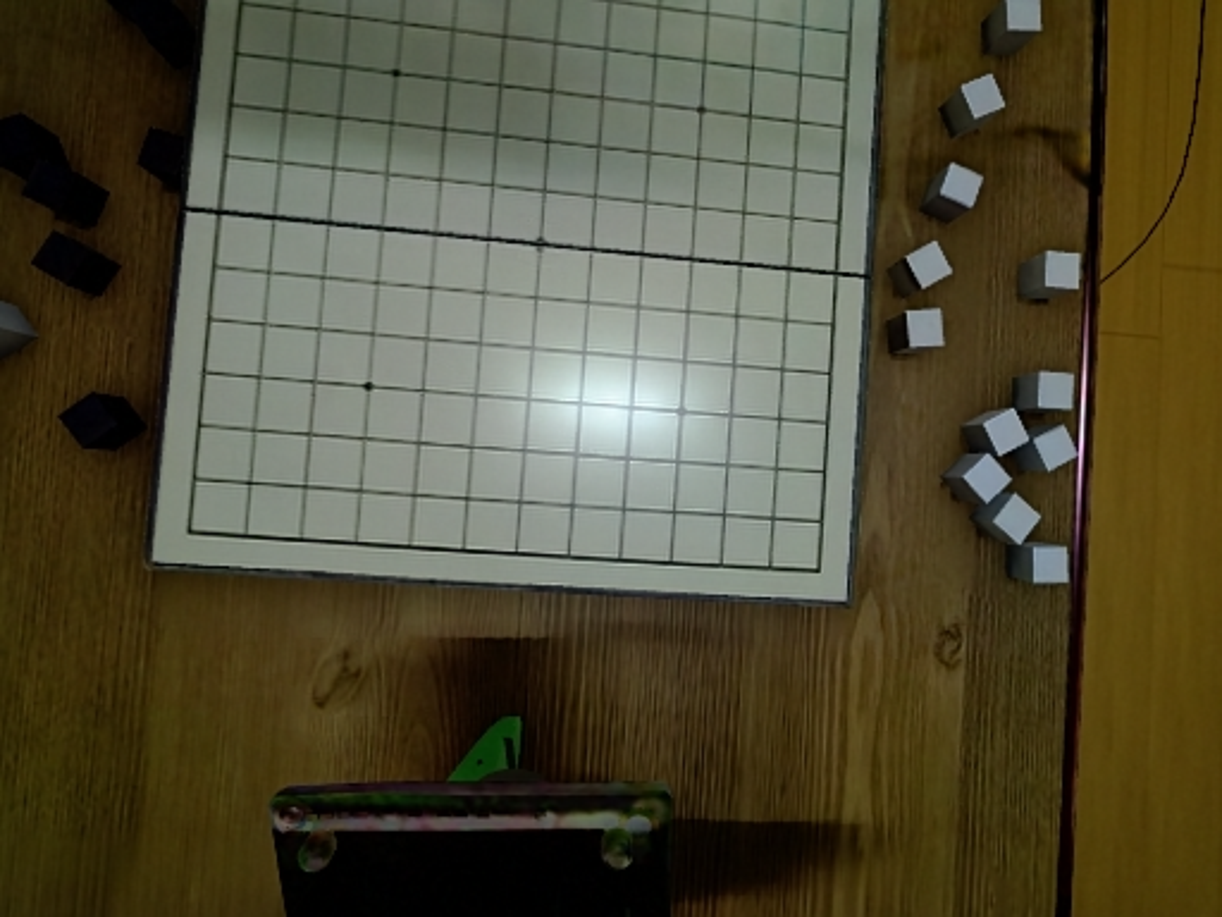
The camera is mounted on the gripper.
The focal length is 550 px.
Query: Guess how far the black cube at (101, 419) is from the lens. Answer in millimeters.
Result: ~144 mm
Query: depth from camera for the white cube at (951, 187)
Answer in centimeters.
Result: ~16.3 cm
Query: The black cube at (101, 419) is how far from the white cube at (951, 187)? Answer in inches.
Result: ~9.7 in
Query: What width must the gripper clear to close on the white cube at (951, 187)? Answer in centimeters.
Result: ~1.4 cm
